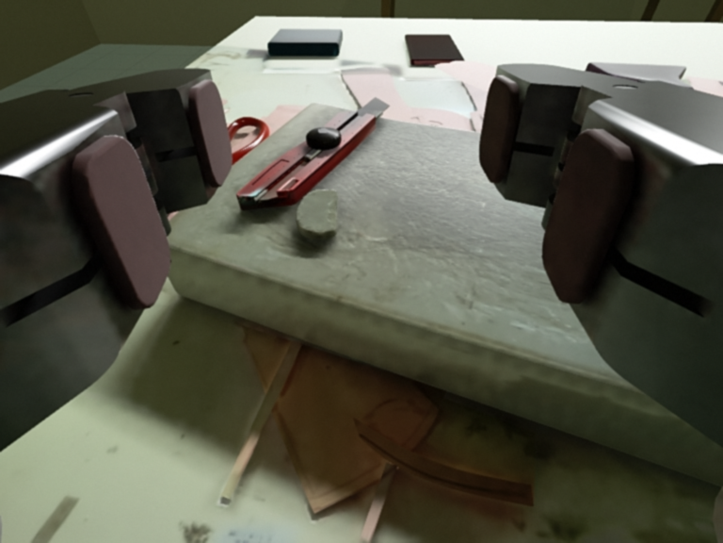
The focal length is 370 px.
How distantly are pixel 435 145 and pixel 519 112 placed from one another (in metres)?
0.18

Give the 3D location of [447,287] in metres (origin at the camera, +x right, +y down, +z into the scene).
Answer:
(0.040, 0.007, 0.172)

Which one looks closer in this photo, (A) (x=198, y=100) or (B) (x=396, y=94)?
(A) (x=198, y=100)

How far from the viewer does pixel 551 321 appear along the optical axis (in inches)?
6.17

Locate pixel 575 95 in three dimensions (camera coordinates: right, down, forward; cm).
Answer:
(5.4, -4.4, 9.4)

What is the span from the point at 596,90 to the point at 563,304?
105 millimetres

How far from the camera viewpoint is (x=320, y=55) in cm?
57.8

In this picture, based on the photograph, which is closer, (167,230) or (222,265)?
(167,230)

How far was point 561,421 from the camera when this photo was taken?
0.534 feet

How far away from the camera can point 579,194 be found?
2.64 inches

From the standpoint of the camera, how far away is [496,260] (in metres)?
0.18

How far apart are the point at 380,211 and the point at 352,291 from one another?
58 millimetres

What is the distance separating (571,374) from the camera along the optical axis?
0.14m

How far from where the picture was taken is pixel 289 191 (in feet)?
0.68

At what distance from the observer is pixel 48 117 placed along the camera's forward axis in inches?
2.55

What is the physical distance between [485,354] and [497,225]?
0.08 metres

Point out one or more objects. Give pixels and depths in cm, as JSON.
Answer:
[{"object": "dark maroon phone", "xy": [431, 47], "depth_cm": 58.0}, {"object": "red utility knife", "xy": [286, 182], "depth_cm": 21.3}, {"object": "dark rectangular case", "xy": [281, 39], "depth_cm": 58.2}, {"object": "small grey stone", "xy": [323, 223], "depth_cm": 19.3}, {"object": "pink offcut sheet", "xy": [475, 70], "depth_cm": 37.1}]

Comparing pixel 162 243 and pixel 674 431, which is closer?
pixel 162 243
